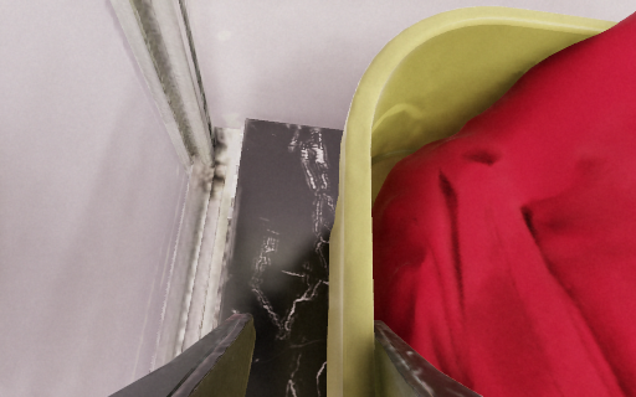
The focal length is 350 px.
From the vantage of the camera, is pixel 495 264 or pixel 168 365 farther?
pixel 495 264

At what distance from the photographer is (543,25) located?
143 mm

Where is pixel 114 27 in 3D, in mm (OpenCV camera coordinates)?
(-105, -88, 179)

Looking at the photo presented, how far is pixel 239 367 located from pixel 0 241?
0.097 m

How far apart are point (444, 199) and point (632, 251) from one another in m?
0.058

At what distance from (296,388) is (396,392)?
18.7 centimetres

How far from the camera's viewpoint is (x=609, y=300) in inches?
4.16

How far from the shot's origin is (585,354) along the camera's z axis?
0.331ft

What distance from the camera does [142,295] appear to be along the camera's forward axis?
0.261 metres

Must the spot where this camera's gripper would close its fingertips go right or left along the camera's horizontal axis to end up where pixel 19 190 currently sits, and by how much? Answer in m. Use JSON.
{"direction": "left", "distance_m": 0.104}

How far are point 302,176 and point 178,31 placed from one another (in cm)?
14.3

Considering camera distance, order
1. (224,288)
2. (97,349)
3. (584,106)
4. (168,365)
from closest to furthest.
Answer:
(168,365) → (584,106) → (97,349) → (224,288)

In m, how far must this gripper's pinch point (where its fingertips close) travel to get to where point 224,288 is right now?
0.160

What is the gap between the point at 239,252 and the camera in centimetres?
25.7

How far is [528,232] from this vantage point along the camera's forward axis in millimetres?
122

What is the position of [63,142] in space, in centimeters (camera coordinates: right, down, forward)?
(-10.7, -2.4, 14.7)

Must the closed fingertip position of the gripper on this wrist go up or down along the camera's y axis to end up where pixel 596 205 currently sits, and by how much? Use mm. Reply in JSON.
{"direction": "up", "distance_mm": 32}

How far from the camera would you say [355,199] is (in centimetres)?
9.9

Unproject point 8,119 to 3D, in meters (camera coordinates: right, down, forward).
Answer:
(-0.103, -0.026, 0.116)

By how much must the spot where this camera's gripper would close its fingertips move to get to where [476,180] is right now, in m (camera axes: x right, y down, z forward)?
(0.062, -0.041, 0.029)

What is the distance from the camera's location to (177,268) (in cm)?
27.6

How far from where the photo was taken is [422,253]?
4.55 inches

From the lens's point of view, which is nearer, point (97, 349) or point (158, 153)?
point (97, 349)

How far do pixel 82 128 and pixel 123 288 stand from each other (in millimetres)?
113

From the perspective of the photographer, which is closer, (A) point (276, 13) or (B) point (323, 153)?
(A) point (276, 13)

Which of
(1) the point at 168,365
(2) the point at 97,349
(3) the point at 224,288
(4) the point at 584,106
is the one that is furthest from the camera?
(3) the point at 224,288

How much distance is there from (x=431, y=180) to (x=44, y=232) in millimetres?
157
